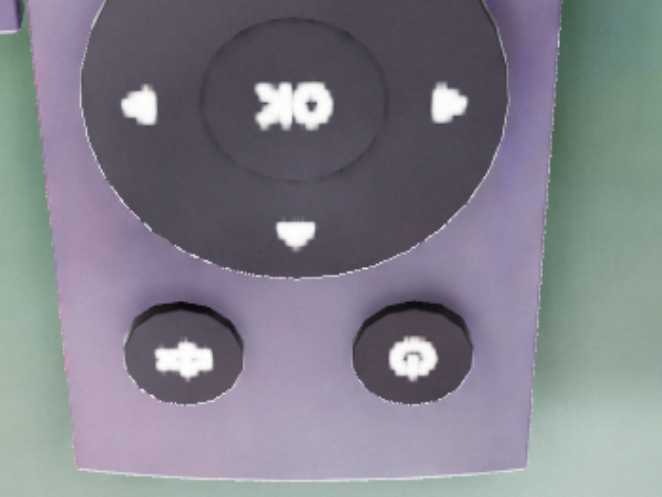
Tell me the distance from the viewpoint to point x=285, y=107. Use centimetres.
13.9 cm

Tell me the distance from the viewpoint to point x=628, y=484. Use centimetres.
18.5 cm

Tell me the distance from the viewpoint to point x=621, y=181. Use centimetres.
16.4 cm

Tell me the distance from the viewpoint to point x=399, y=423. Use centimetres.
15.9 cm

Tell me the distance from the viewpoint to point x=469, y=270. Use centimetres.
15.0 cm

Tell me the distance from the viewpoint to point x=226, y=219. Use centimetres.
14.5 cm

